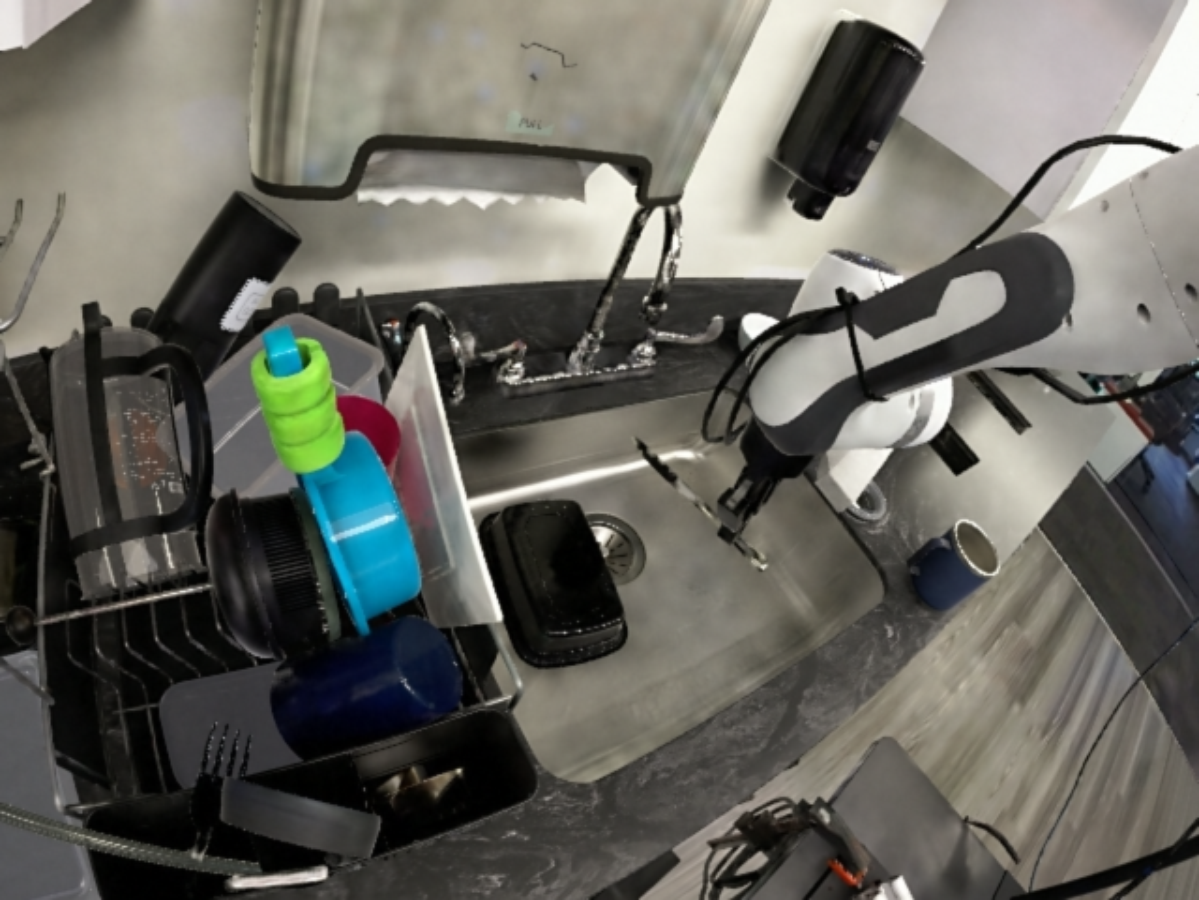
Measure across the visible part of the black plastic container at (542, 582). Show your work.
Real span ≈ 20.8 cm
Edge pixels: (526, 502), (579, 663)
Apparent span = sqrt((579 - 526)^2 + (663 - 502)^2) = 169 px
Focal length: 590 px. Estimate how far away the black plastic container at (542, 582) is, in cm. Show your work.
Depth = focal length * real span / apparent span = 590 * 20.8 / 169 = 72.6 cm
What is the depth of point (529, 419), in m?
0.71
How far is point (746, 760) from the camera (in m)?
0.49
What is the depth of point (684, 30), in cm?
31.9
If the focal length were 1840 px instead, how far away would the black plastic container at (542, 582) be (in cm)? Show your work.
Depth = focal length * real span / apparent span = 1840 * 20.8 / 169 = 226.5 cm
